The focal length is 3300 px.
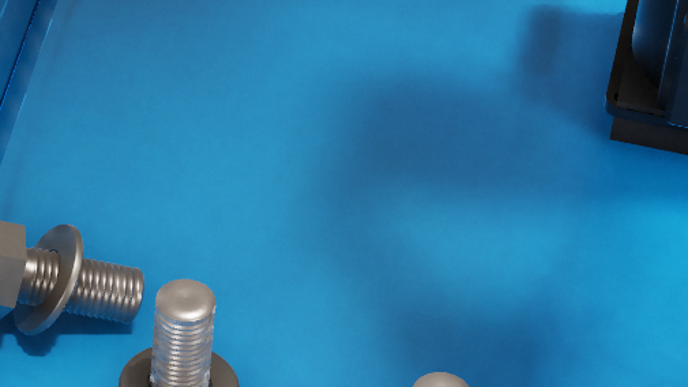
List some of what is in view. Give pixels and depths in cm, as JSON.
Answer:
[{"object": "silver bolt", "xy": [183, 345], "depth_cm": 87.8}]

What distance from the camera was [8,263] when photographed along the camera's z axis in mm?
906

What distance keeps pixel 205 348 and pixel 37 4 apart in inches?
7.87

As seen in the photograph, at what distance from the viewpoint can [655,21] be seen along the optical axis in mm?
989

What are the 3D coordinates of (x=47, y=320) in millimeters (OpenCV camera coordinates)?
(-82, 35, 911)

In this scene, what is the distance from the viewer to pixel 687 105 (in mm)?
983

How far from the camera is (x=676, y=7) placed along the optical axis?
970 mm

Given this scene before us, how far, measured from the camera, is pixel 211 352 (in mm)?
910

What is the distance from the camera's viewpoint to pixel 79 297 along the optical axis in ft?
3.013

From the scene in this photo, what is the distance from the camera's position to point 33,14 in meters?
1.040

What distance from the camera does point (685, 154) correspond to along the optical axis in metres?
1.003

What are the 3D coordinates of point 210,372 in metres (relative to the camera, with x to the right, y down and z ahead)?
(-0.037, 0.049, 0.905)
